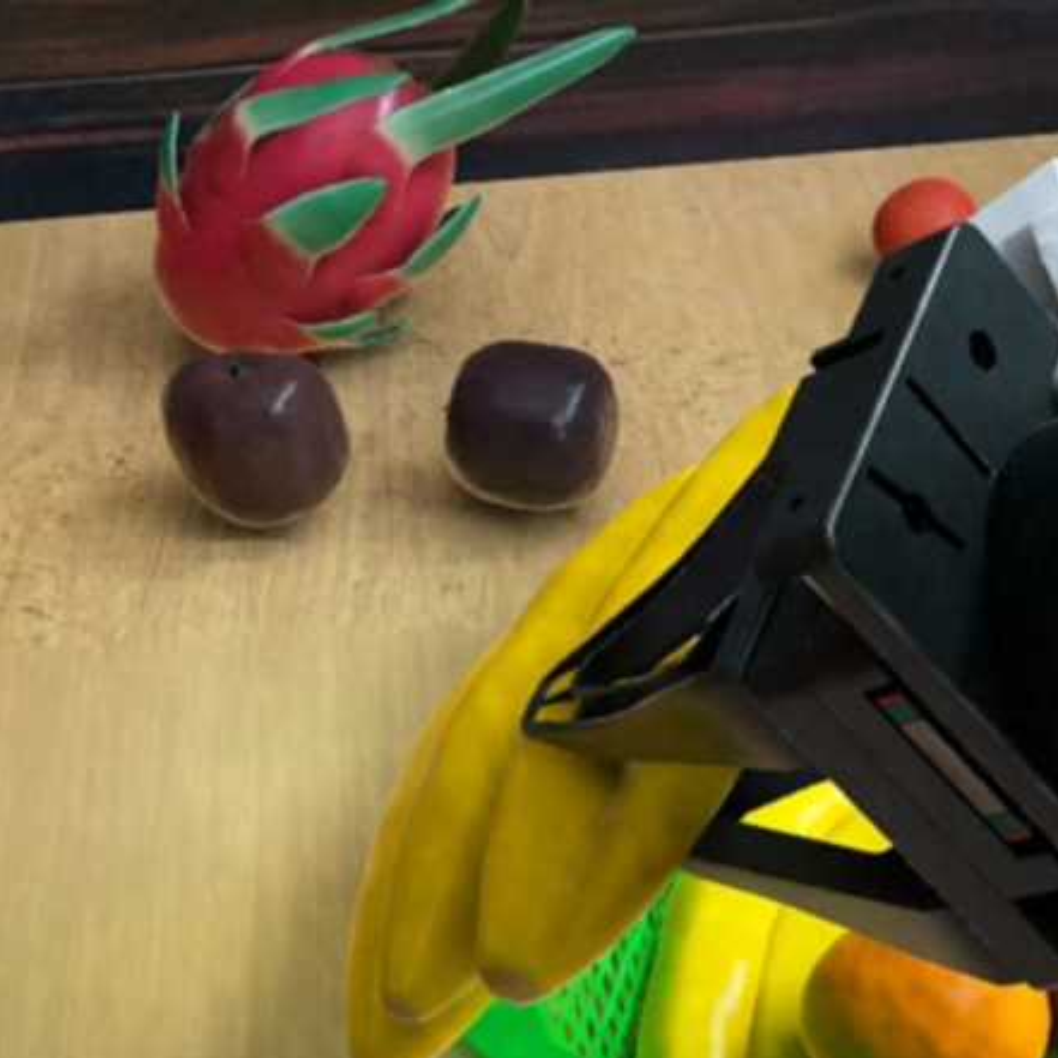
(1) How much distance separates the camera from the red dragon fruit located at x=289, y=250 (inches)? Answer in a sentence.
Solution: The camera depth at the red dragon fruit located at x=289, y=250 is 35.8 inches.
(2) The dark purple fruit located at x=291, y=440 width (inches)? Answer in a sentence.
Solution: For the dark purple fruit located at x=291, y=440, the width is 2.3 inches.
